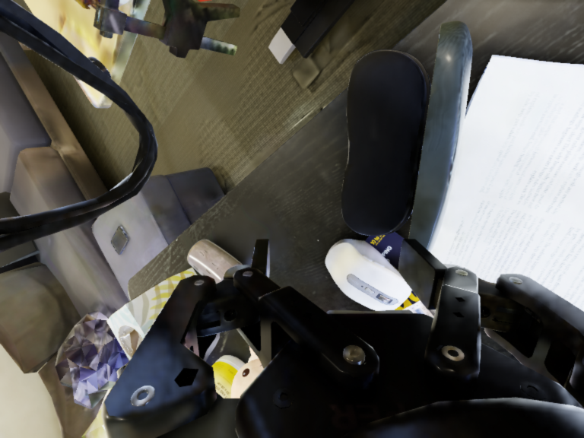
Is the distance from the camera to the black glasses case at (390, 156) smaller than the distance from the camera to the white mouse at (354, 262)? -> yes
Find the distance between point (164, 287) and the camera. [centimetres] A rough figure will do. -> 48 cm
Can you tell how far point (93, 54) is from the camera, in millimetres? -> 440 mm
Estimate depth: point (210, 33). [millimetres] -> 1206 mm
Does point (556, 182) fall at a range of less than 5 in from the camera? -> no
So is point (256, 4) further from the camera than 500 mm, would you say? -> yes
